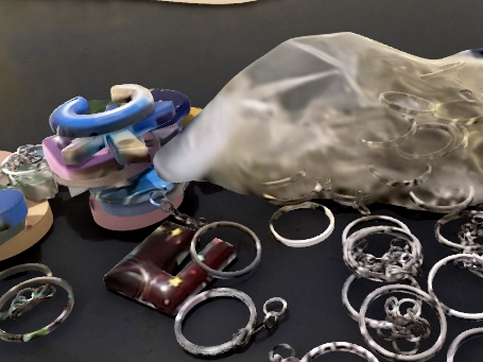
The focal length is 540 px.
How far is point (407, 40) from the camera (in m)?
0.44
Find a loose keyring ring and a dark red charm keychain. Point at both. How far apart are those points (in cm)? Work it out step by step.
Loose keyring ring: pixel (400, 358), depth ≈ 16.4 cm
Dark red charm keychain: pixel (139, 277), depth ≈ 20.1 cm
Offset across the image ≈ 9.2 cm
Depth offset = 20.1 - 16.4 = 3.7 cm
Distance = sqrt(offset across the image^2 + depth offset^2) = sqrt(9.2^2 + 3.7^2) = 9.9 cm
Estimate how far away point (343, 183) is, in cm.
23.6
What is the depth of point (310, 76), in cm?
26.1
